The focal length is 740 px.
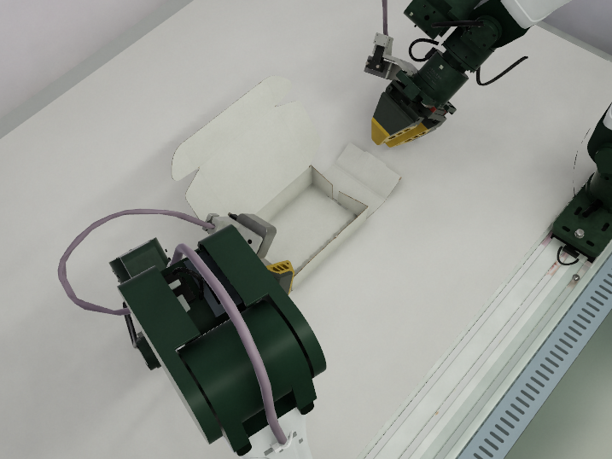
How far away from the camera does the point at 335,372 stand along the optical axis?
2.952 feet

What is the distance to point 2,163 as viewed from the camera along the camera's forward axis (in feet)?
3.571

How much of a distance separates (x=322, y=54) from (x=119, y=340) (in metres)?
0.565

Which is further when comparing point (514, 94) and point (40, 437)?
point (514, 94)

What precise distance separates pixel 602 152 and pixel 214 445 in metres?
0.577

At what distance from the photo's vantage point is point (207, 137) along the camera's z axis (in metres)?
0.922

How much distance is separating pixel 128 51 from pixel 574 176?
2.364ft

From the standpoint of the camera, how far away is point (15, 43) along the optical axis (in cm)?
109.7

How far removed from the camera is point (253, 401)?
1.536 ft

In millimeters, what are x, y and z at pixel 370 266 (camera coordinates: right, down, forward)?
(84, 49, 980)

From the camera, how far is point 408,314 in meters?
0.941

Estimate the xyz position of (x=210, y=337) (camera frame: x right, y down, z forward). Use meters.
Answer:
(-0.061, 0.069, 0.478)

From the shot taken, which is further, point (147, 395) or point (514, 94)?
point (514, 94)

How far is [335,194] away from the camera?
104.4 centimetres

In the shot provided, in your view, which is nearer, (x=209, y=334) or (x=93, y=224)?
(x=209, y=334)

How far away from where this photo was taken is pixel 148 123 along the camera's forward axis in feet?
3.694

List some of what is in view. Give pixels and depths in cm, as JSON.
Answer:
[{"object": "white cardboard box", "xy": [263, 135], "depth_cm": 97.2}]

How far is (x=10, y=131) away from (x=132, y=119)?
0.184 m
